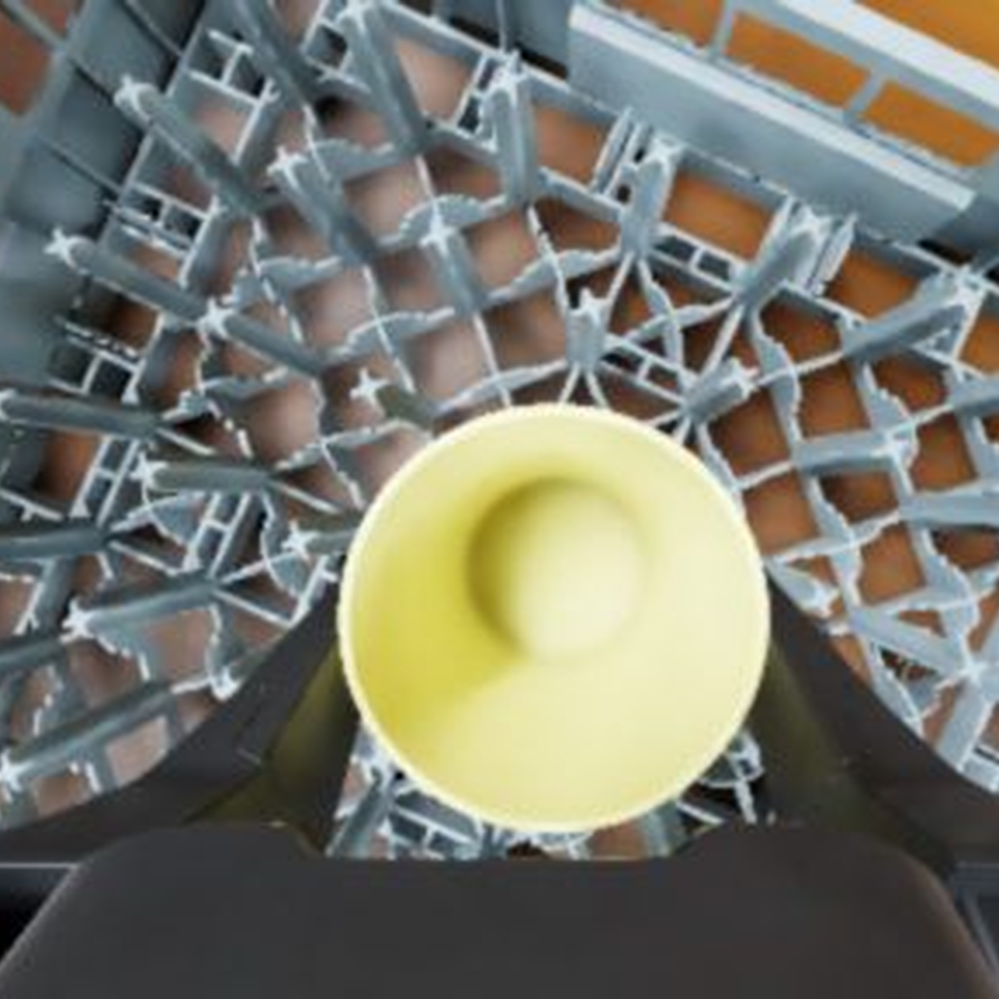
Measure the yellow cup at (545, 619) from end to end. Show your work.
Actual size ≈ 7.6 cm
Edges: (340, 619), (770, 619)
Apparent size = 770 - 340 = 430 px
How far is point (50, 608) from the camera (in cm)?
29.6
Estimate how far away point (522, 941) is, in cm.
2.7
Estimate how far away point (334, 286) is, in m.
0.305
